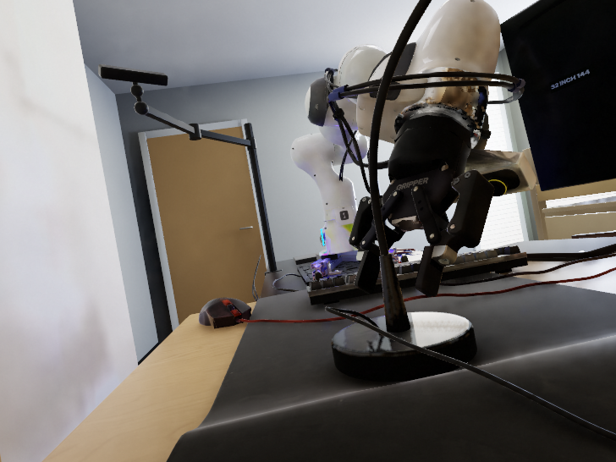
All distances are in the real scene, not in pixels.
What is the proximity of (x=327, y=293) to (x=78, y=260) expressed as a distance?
0.785 meters

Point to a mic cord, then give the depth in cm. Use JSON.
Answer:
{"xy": [461, 364], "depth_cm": 19.2}

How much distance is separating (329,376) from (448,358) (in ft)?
0.410

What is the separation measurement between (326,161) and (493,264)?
0.657 meters

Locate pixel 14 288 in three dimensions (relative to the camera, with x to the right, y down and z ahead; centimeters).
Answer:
(-58.6, 11.4, 74.8)

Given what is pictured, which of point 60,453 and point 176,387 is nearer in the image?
point 60,453

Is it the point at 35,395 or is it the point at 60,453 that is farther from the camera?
the point at 35,395

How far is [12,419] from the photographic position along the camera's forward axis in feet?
2.230

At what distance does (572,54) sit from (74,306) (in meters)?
1.286

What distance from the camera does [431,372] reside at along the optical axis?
258 millimetres

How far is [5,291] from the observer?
0.721m

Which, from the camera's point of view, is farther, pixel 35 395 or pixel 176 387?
pixel 35 395

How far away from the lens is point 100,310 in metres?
1.083

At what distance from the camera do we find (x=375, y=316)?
0.463m

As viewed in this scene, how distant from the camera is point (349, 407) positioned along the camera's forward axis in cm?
20.4

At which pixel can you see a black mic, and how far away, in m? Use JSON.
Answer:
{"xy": [434, 327], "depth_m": 0.305}

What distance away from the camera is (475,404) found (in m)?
0.180

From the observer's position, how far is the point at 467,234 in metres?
0.284

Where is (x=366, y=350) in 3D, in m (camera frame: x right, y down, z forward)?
(0.044, 0.090, 0.276)
